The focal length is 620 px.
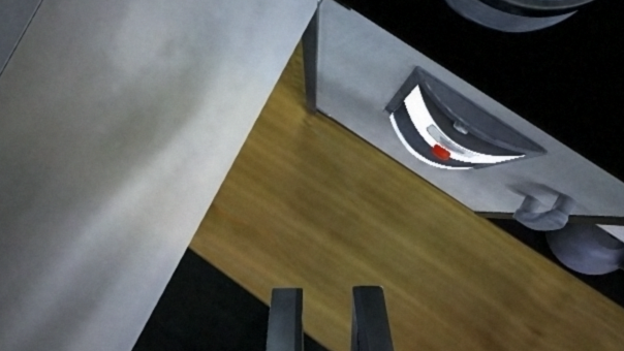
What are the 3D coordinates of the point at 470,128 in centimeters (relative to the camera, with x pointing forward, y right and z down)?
(43.2, 11.1, -3.3)

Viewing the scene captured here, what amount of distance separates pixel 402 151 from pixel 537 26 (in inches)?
17.03

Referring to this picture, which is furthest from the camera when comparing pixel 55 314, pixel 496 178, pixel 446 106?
pixel 496 178

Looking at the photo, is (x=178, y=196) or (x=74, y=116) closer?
(x=74, y=116)

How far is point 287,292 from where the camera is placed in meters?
0.13

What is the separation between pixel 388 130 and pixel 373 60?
239 mm

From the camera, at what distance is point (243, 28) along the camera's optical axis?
233 mm

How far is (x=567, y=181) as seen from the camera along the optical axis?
466 mm

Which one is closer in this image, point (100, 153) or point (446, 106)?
point (100, 153)

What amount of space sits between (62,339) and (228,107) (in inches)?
4.76

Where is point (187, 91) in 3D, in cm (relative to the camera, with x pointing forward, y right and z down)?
(20.6, -4.1, -2.8)

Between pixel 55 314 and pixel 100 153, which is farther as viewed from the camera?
pixel 55 314

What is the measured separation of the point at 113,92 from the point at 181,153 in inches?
3.71

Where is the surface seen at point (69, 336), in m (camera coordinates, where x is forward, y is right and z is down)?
(0.221, -0.087, 0.057)

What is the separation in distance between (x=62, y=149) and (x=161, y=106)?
5.4 centimetres

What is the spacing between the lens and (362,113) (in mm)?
722

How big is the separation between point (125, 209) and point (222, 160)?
5.20 inches

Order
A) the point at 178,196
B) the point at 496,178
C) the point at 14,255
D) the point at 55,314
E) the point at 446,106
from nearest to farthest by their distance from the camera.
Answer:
1. the point at 14,255
2. the point at 55,314
3. the point at 178,196
4. the point at 446,106
5. the point at 496,178

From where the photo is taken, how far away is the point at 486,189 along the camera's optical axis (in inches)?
27.12

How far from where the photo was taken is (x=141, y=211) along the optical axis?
227 mm

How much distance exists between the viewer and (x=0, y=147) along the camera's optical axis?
0.365 feet

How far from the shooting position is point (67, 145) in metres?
0.14

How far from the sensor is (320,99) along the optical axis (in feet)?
2.67
